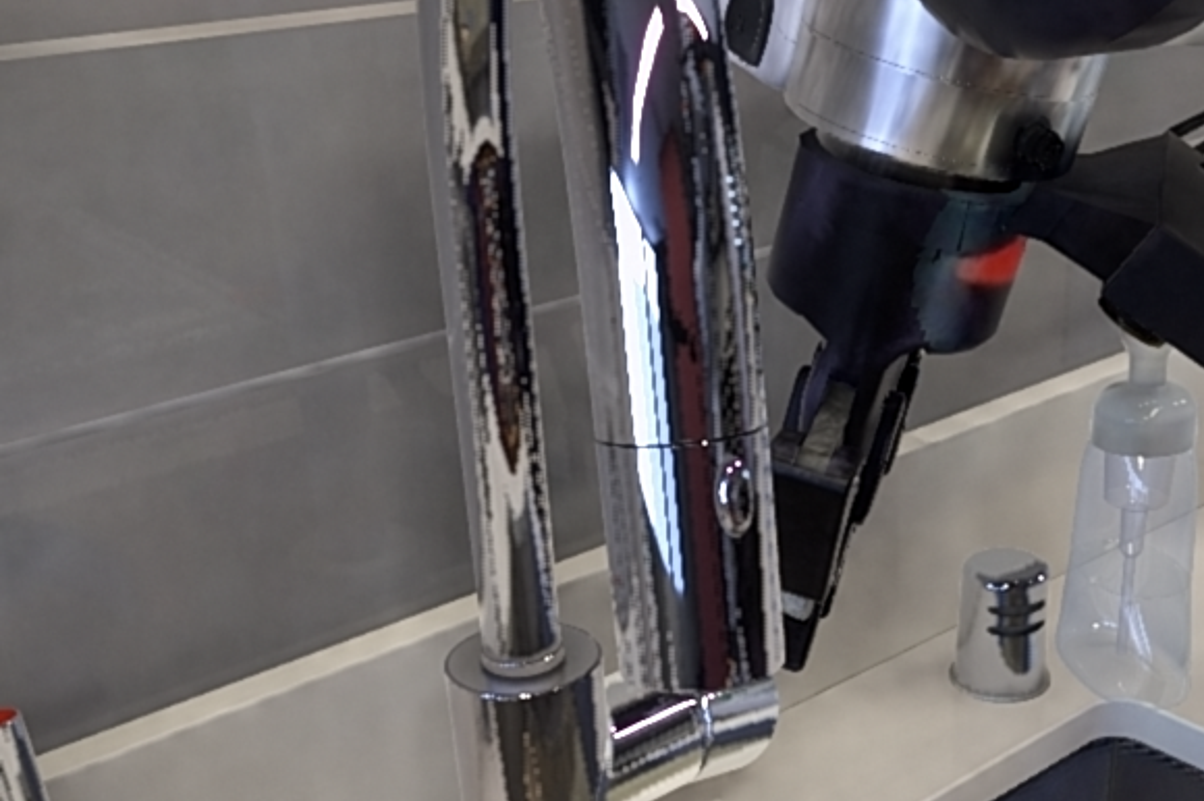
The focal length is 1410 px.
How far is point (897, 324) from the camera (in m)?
0.412
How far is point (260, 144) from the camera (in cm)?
42.3
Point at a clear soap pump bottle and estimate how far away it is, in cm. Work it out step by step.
Pixel: (1153, 509)
Endpoints: (1121, 707), (1130, 456)
Apparent size = √((1130 - 1121)² + (707 - 456)²) = 251 px
True size ≈ 11.2 cm
Depth = focal length · true size / apparent size = 1410 · 11.2 / 251 = 62.9 cm
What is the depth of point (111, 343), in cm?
41.4
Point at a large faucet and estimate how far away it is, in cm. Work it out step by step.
Pixel: (657, 382)
Endpoints: (581, 308), (755, 285)
Apparent size = √((755 - 581)² + (308 - 285)²) = 176 px
True size ≈ 2.6 cm
Depth = focal length · true size / apparent size = 1410 · 2.6 / 176 = 20.8 cm
